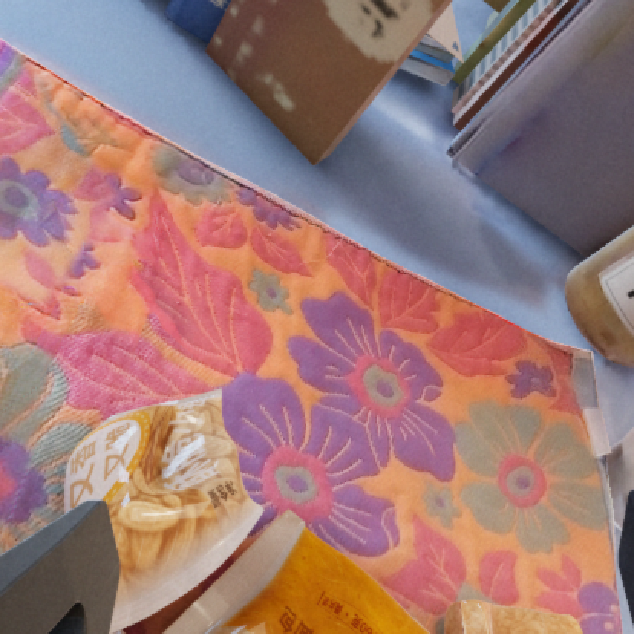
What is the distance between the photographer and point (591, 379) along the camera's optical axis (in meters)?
0.55

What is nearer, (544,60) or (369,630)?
(369,630)

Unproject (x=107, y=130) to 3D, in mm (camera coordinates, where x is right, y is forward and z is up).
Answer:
(-119, 447, 106)

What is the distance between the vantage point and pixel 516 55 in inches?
24.01

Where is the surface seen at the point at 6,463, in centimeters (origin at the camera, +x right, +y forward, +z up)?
(-13.1, 32.6, -6.2)

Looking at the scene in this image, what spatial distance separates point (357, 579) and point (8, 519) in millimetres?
154

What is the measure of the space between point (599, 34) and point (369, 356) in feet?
0.99

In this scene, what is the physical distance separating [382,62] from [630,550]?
412 millimetres

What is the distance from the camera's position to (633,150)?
61.2 cm

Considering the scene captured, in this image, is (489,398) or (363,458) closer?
(363,458)

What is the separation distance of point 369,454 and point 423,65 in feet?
1.20

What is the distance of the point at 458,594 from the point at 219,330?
0.19 m

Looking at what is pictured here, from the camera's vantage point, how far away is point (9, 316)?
0.36 meters

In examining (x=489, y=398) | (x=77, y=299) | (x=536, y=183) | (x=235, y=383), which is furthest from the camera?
(x=536, y=183)

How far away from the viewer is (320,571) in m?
0.34

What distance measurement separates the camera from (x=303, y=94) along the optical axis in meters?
0.52

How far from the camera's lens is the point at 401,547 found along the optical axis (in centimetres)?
40.6

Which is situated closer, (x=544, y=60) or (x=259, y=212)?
(x=259, y=212)

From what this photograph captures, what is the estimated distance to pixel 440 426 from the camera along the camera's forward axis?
46.8 centimetres

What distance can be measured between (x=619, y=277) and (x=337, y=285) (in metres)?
0.25

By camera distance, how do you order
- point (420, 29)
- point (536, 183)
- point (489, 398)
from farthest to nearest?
point (536, 183) → point (489, 398) → point (420, 29)

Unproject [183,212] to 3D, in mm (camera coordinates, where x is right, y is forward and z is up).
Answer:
(-76, 444, 60)

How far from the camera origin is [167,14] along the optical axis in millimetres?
538
